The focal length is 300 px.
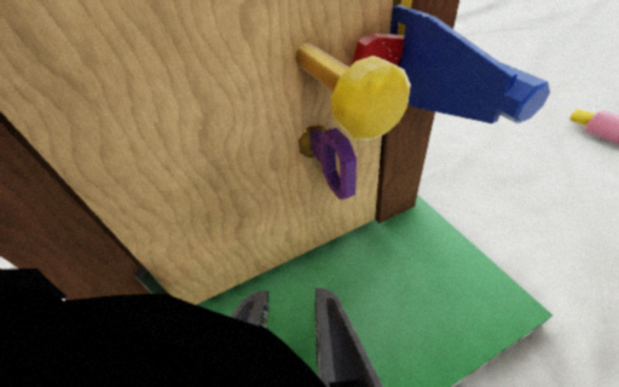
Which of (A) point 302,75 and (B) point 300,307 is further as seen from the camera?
(B) point 300,307

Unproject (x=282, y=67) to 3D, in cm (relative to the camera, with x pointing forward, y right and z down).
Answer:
(12.6, -1.1, -5.3)

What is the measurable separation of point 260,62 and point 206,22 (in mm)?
24

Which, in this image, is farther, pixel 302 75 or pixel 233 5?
pixel 302 75

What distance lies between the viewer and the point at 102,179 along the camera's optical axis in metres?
0.121

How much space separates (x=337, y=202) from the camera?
0.200 metres

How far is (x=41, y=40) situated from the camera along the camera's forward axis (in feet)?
0.290

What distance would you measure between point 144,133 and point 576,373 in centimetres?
25.5

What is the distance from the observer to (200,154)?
134 mm

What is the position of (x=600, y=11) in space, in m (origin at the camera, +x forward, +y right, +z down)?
(0.526, 0.509, -0.319)

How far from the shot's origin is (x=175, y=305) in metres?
0.016

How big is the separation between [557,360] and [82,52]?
27.2cm

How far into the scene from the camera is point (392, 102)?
3.57 inches

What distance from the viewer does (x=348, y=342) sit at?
0.281ft

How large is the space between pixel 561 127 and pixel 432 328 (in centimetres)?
29.1

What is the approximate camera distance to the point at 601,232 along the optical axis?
0.224 meters

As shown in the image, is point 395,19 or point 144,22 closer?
point 144,22

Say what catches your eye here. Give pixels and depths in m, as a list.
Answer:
- pink cylinder [606, 122]: 0.295 m
- purple ring [343, 188]: 0.140 m
